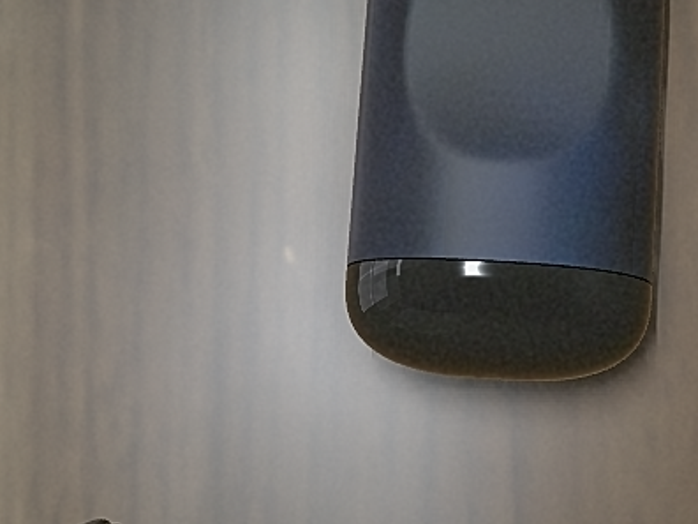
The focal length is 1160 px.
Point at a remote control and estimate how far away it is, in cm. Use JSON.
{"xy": [571, 20], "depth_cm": 15.2}
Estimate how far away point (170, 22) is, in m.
0.173
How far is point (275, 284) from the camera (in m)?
0.167
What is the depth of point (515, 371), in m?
0.152
